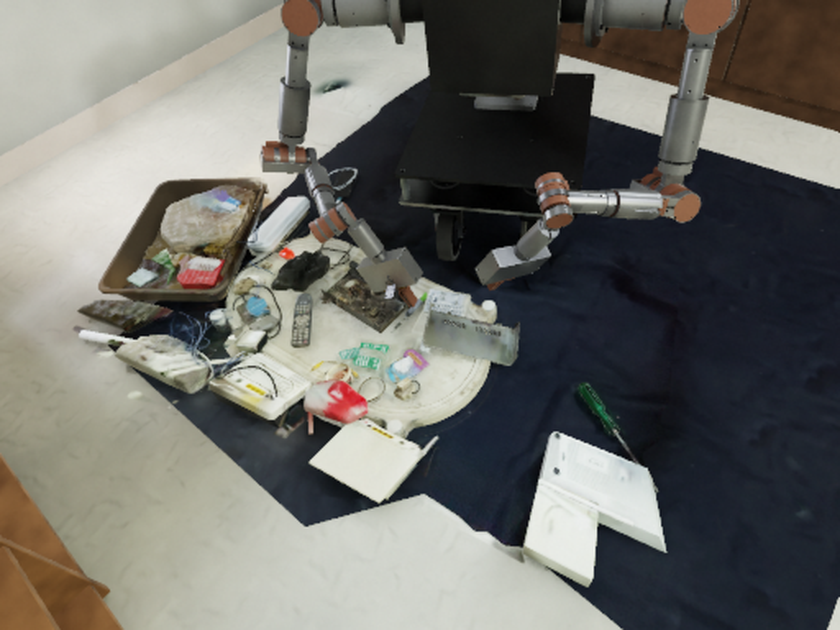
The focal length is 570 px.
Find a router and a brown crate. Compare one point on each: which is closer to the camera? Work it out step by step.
Router: pixel (381, 450), depth ≈ 130.7 cm
Brown crate: pixel (123, 258), depth ≈ 184.0 cm
Comparison: 130.7 < 184.0
Answer: router
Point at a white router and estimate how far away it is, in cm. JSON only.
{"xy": [627, 501], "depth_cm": 121.4}
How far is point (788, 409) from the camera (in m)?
1.359
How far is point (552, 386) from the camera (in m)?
1.467
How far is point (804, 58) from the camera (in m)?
1.877
